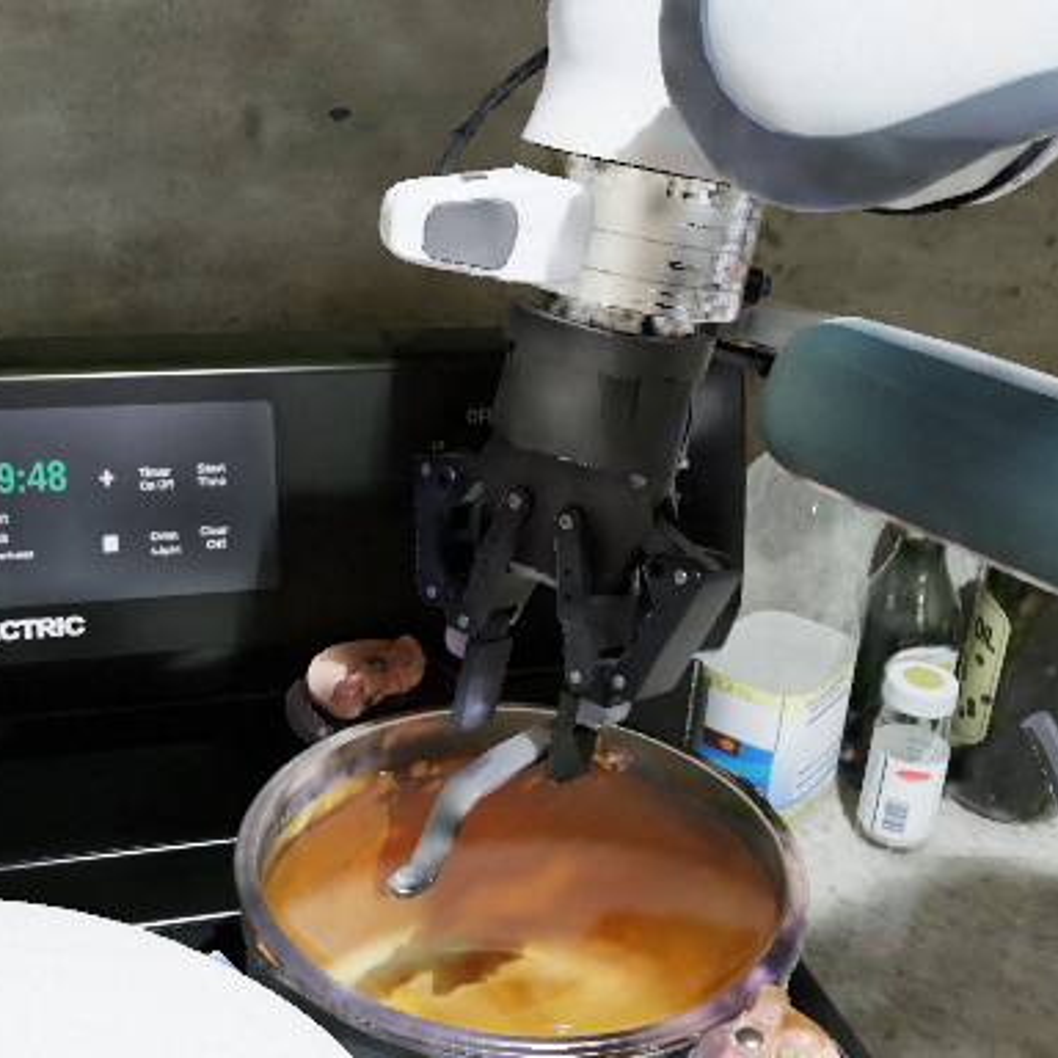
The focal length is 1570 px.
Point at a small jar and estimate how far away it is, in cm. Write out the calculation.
Position in the image: (896, 759)
Endpoints: (865, 774), (941, 789)
Size in the image = sqrt((941 - 865)^2 + (789 - 774)^2) = 77 px
True size ≈ 4.5 cm
Distance = focal length * true size / size in the image = 1570 * 4.5 / 77 = 91.8 cm
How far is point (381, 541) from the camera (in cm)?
76.6
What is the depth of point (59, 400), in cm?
71.2
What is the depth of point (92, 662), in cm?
73.9
